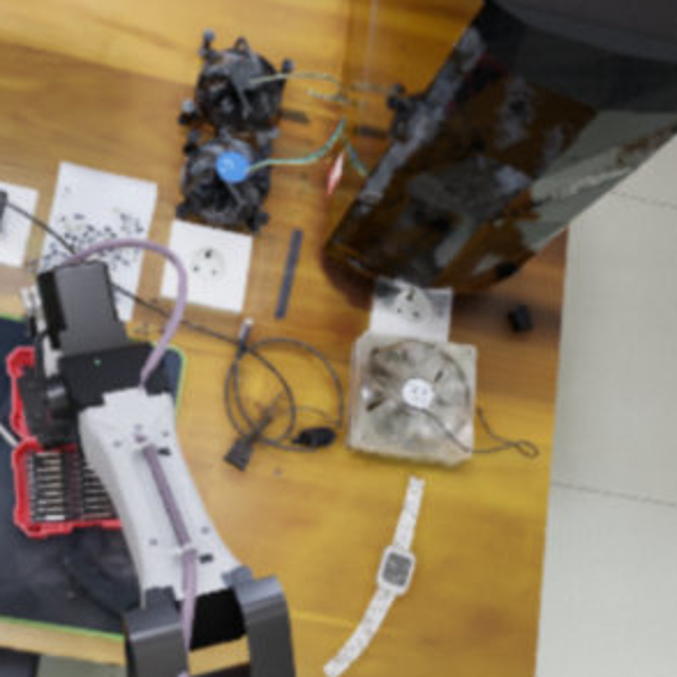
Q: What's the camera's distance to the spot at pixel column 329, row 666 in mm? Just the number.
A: 1030
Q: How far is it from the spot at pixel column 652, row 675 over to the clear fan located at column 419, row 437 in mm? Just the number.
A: 1080
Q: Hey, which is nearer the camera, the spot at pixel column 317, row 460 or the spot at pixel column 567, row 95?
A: spot at pixel column 567, row 95
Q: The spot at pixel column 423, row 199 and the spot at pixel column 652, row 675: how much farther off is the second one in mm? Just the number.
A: 942
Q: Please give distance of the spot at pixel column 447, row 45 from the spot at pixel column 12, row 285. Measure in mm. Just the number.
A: 491
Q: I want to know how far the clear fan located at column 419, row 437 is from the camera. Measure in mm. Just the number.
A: 1097
